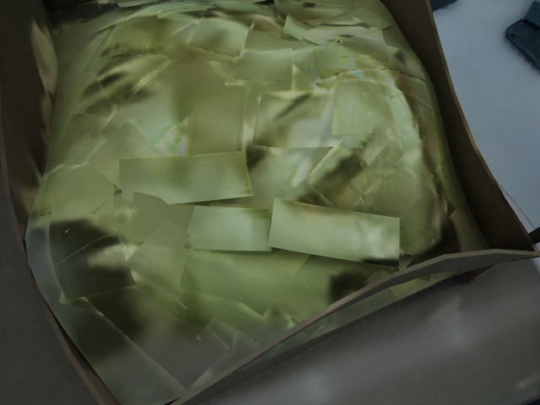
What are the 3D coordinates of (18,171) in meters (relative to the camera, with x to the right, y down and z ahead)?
(-0.088, -0.011, 0.177)

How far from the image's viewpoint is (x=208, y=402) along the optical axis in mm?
219

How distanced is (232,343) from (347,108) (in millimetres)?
92

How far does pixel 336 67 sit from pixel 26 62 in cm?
12.8

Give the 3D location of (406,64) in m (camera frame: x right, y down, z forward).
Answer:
(0.057, -0.057, 0.209)

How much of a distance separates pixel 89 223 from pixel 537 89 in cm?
26.9

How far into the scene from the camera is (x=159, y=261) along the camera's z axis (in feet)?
0.527

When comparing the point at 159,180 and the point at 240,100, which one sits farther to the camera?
the point at 240,100

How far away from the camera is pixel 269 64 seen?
8.08 inches

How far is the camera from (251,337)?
0.515 feet

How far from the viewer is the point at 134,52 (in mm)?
201

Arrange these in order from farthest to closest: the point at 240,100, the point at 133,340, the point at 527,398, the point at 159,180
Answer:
the point at 527,398, the point at 240,100, the point at 159,180, the point at 133,340

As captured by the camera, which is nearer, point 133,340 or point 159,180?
point 133,340

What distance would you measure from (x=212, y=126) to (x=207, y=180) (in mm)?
26

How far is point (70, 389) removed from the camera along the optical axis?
0.709ft

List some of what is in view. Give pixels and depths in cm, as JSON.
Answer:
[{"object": "strip", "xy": [365, 243], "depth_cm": 17.3}, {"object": "brown cardboard box", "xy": [461, 147], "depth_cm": 20.6}]

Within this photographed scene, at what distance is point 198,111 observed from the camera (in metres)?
0.196

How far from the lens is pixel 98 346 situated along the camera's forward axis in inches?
5.95
